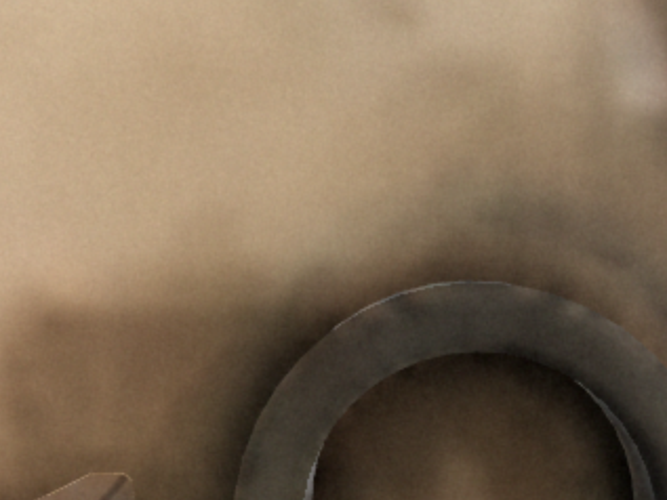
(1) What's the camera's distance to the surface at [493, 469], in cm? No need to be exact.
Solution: 12 cm
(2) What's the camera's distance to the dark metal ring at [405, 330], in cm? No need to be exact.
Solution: 11 cm
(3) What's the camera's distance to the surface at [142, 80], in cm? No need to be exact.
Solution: 13 cm
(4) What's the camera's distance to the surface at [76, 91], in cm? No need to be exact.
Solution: 13 cm
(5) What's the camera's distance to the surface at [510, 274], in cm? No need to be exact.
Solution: 12 cm
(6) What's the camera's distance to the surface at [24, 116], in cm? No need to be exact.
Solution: 13 cm
